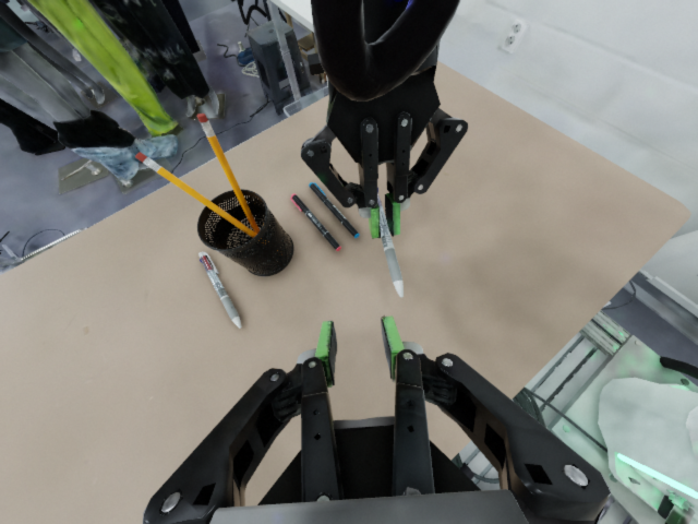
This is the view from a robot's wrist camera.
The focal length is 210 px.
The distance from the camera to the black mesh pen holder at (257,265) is twenty-eight centimetres.
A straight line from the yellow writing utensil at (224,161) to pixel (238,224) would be eight centimetres long.
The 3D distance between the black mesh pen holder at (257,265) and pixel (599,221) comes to fifty-one centimetres.
